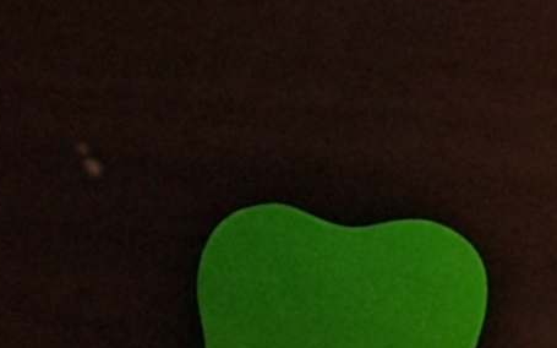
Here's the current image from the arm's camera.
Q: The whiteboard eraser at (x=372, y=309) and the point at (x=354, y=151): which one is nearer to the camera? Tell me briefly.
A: Closer: the whiteboard eraser at (x=372, y=309)
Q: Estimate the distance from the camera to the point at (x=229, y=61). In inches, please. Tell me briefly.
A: 7.4 in.
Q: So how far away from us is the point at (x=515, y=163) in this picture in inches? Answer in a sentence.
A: It's 7.1 in away.
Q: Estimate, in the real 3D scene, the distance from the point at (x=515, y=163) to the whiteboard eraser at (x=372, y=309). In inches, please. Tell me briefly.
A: Somewhere around 1.5 in.
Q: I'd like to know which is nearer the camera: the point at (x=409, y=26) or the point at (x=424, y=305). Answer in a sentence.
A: It looks like the point at (x=424, y=305) is nearer.
